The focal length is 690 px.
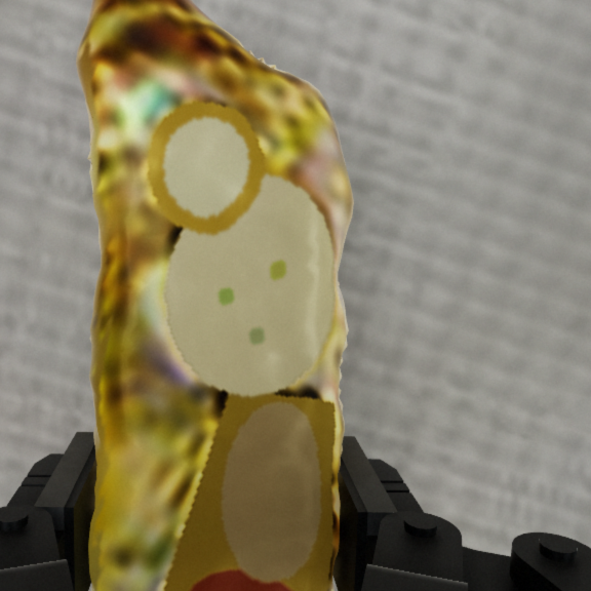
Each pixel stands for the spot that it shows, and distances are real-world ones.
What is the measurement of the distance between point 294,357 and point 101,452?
0.039 metres

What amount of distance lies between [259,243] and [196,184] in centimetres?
1.4

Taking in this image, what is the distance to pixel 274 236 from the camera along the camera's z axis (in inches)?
4.53

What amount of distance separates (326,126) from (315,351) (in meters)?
0.038

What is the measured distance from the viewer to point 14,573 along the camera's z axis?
8.2 cm

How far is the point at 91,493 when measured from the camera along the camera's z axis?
127 mm

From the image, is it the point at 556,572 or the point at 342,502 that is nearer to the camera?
the point at 556,572

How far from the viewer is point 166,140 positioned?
0.110 metres

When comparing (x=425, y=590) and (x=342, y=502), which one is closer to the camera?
(x=425, y=590)

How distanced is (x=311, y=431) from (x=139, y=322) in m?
0.035

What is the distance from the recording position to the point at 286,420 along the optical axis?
0.393 ft

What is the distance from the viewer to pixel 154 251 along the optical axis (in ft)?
0.373

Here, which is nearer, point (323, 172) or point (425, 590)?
point (425, 590)

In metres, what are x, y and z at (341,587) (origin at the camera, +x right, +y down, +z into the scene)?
(0.008, 0.053, 0.129)

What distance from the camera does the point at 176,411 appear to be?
0.386ft

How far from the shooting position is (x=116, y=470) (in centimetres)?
12.1

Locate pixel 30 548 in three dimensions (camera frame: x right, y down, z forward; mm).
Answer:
(-38, 36, 96)

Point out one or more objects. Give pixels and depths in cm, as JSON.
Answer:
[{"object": "golden snack bag", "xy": [252, 172], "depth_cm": 11.2}]
